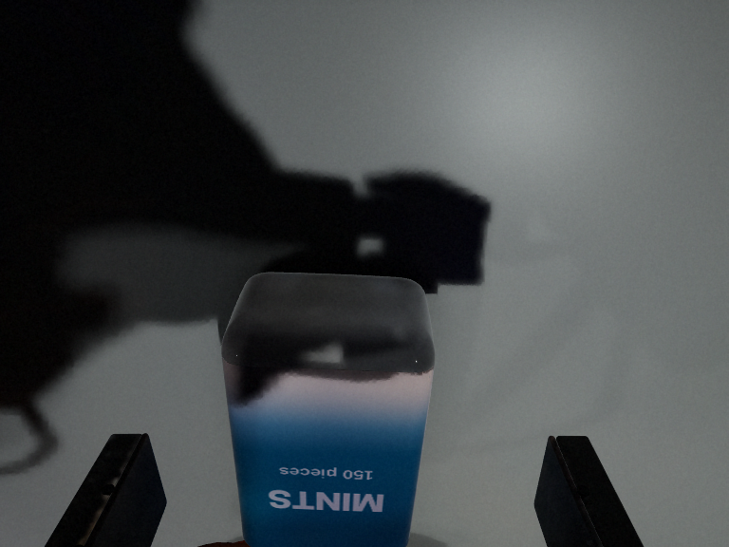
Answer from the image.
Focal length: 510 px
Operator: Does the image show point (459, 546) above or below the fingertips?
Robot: below
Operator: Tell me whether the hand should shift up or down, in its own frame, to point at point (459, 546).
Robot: down
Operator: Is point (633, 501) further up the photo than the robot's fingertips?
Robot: no
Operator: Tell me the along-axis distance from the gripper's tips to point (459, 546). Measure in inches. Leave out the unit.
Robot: 2.5
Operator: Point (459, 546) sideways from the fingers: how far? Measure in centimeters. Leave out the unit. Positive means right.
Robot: 4.7
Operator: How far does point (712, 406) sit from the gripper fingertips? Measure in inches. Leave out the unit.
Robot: 6.1
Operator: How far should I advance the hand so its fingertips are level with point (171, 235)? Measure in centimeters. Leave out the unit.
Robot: 6.2
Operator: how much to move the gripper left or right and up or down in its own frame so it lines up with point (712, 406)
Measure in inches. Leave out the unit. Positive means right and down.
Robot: [5.2, 2.0]
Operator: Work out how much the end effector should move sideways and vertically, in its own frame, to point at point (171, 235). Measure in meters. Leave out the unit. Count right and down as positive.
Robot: [-0.057, -0.019]
